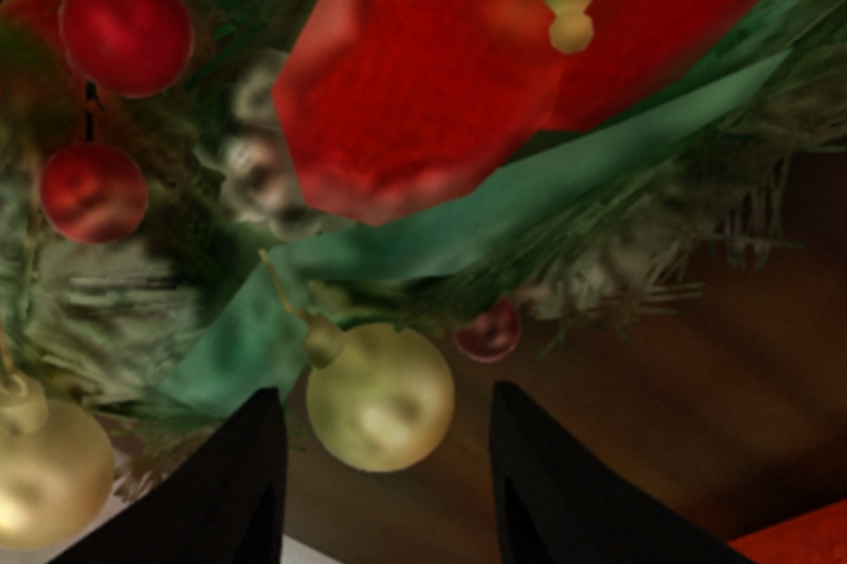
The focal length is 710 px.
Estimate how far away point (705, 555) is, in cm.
6.1
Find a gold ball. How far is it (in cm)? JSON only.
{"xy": [19, 503], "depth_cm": 10.4}
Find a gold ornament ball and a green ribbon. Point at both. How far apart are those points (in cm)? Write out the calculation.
Gold ornament ball: at (407, 413), depth ≈ 10.5 cm
Green ribbon: at (227, 373), depth ≈ 10.6 cm
Difference in the image plane ≈ 2.8 cm
Depth difference = 10.6 − 10.5 = 0.1 cm
Straight-line distance = √(difference in the image plane² + depth difference²) = √(2.8² + 0.1²) = 2.8 cm
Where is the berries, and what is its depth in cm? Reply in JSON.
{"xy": [119, 53], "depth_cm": 7.4}
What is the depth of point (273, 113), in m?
0.101
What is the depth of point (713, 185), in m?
0.122
